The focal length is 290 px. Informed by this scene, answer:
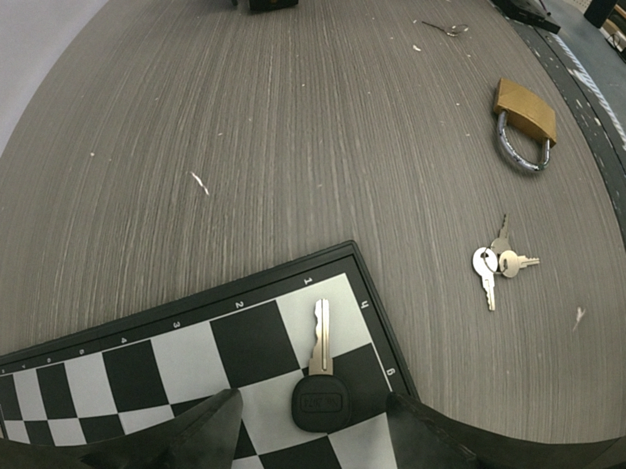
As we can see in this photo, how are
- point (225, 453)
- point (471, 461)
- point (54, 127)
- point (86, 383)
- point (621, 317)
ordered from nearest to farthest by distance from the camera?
point (471, 461) → point (225, 453) → point (86, 383) → point (621, 317) → point (54, 127)

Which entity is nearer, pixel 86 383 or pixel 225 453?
pixel 225 453

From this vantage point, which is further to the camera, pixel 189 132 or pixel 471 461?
pixel 189 132

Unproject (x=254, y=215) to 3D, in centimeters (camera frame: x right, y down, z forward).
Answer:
(-3.6, -1.1, 17.5)

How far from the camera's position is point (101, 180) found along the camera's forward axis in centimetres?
18.7

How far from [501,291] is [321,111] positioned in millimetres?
178

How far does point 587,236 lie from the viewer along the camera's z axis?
0.169 meters

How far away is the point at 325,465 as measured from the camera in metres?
0.107

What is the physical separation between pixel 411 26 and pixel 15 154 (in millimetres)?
485

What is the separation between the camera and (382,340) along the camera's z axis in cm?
12.9

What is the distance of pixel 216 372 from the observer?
12.4 centimetres

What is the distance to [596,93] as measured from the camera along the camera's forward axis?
240 millimetres

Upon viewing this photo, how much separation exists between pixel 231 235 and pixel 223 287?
4.2 centimetres

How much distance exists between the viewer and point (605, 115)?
22.4 centimetres

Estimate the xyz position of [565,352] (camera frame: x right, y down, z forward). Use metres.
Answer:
(0.178, 0.083, 0.139)

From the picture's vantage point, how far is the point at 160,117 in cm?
20.7

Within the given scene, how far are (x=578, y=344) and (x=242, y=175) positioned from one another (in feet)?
0.894
